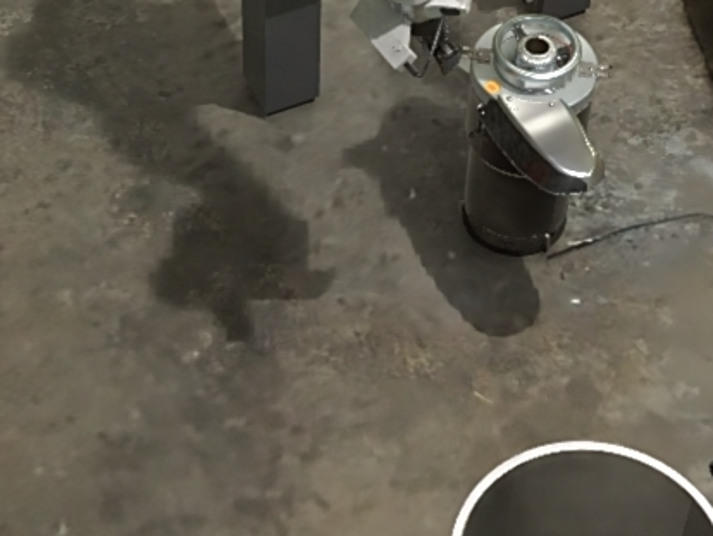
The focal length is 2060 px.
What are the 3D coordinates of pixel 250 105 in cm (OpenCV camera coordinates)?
(-20.7, -31.6, 402.5)

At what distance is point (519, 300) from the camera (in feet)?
12.338

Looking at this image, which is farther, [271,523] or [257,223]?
[257,223]

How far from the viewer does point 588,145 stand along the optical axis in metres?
3.432

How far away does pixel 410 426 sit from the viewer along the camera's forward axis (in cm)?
359.2

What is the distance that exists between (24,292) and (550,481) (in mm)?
1102

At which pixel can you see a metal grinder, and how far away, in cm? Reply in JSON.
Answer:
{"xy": [545, 73], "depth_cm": 346.8}

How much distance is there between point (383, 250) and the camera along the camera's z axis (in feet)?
12.534

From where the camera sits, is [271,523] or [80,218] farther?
[80,218]

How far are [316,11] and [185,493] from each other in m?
0.938

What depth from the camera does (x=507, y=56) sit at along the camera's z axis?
11.635 ft

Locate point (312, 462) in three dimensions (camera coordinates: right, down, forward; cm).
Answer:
(-7.4, 33.0, 354.3)

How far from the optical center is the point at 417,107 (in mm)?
4036

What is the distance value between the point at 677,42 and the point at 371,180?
73.2cm

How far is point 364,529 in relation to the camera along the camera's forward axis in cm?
346.8

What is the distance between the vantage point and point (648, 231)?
3.866m

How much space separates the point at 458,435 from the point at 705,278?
581 millimetres
